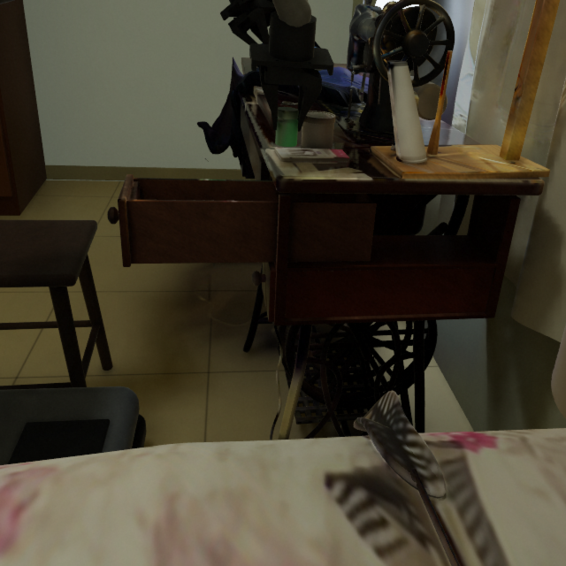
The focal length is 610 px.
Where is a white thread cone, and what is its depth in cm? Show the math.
Location: (403, 139)
Opposite edges: (401, 61), (412, 163)
Span in pixels = √((412 − 401)² + (163 − 61)²) = 103 px
True span ≈ 14.1 cm
Distance from the camera = focal length × true span / span in pixels = 610 × 14.1 / 103 = 83.5 cm
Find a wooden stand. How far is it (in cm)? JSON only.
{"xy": [444, 159], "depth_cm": 91.8}
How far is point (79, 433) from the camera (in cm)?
112.0
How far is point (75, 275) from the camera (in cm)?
122.3
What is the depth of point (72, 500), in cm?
35.4
